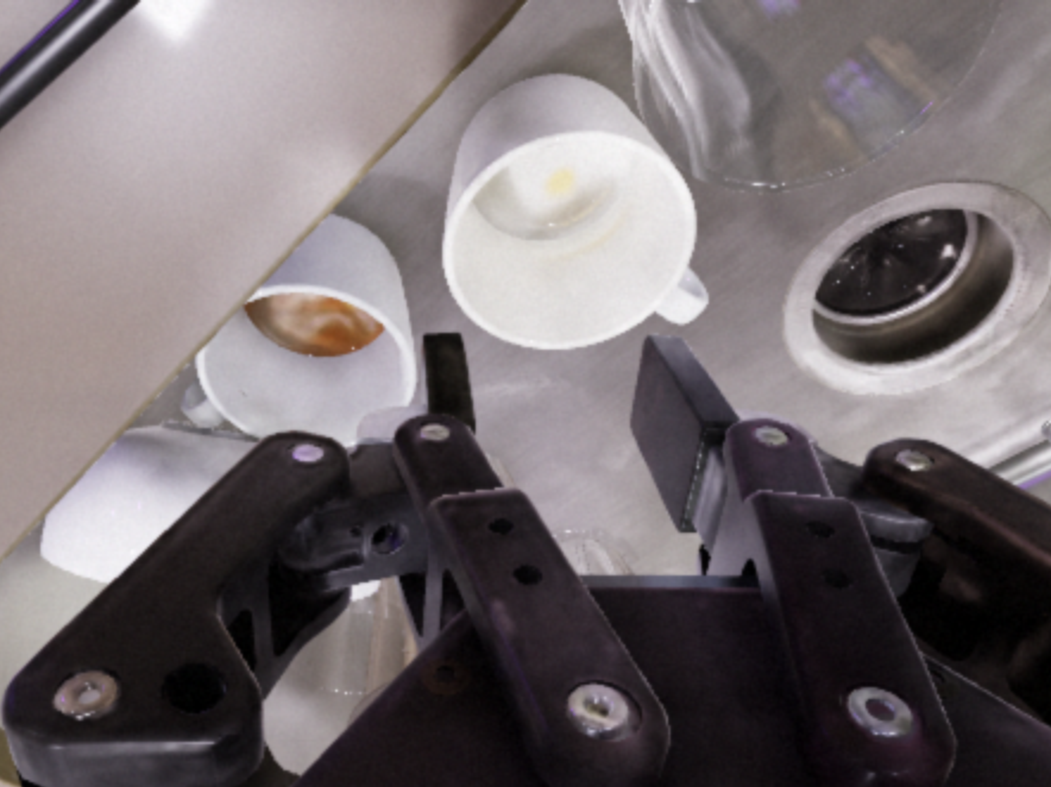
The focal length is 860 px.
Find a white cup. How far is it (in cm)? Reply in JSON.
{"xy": [533, 236], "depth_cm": 37.4}
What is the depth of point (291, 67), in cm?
15.4
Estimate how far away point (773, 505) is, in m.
0.10
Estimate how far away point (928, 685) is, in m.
0.08
